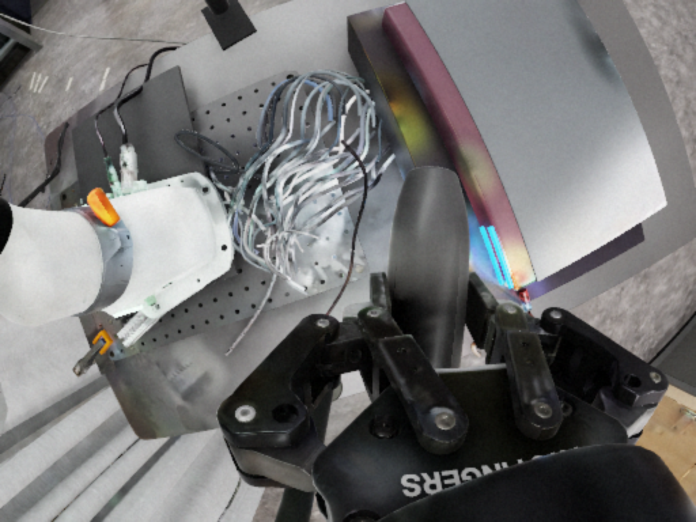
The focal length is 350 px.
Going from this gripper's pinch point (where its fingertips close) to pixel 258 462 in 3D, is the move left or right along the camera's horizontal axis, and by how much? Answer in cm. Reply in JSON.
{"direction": "left", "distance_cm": 5.9}

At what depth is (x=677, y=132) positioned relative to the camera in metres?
0.432

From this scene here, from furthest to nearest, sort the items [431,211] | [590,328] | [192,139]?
1. [192,139]
2. [431,211]
3. [590,328]

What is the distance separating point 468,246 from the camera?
14.9cm

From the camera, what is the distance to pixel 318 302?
46.8cm

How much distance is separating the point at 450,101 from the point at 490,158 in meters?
0.070

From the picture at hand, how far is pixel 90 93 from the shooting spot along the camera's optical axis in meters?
1.212

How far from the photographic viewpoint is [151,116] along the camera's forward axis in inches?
16.05

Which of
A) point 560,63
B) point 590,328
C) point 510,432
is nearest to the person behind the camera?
point 510,432

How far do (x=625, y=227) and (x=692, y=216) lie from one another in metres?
0.392

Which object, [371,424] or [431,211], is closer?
[371,424]

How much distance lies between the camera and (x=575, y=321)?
109 millimetres

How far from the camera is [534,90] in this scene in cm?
30.6

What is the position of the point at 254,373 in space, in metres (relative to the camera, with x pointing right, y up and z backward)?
(-0.026, -0.032, -0.092)

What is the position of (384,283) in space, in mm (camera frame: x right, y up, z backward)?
(16, -10, -152)

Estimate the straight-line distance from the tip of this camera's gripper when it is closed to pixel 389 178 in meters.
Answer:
0.310

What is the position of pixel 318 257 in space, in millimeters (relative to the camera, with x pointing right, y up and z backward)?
(-38, 4, -447)

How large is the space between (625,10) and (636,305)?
142.8cm

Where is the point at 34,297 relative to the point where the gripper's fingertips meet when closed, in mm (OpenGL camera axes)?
(-298, -15, -33)

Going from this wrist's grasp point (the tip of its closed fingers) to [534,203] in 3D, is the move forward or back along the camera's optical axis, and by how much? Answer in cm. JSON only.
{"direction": "forward", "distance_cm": 14.8}

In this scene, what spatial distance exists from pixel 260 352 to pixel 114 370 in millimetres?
278

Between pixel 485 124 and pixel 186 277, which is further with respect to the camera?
pixel 186 277

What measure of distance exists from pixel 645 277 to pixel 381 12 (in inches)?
69.18

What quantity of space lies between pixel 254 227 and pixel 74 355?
688 millimetres

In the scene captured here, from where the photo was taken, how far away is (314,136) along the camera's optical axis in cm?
41.0

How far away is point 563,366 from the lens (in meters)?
0.115

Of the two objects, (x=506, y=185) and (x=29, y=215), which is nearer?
(x=29, y=215)
